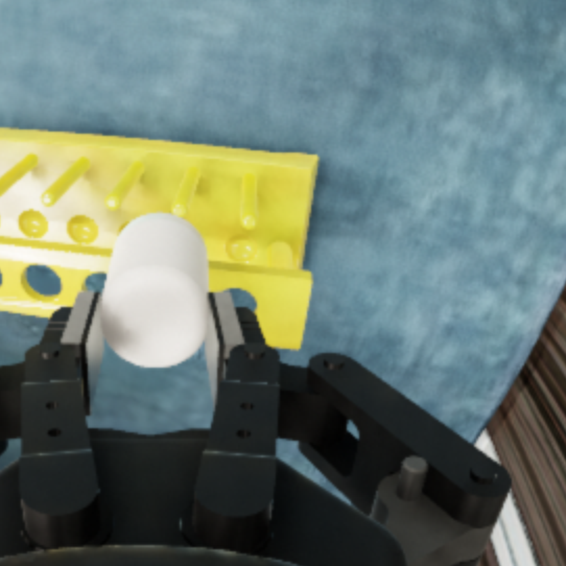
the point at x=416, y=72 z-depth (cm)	32.4
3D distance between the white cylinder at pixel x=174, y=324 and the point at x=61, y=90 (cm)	21.1
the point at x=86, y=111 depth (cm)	32.5
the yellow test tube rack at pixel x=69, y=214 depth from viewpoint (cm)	33.7
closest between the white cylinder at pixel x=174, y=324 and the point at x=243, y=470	point at x=243, y=470
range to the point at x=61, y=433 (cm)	9.9
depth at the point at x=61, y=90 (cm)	31.9
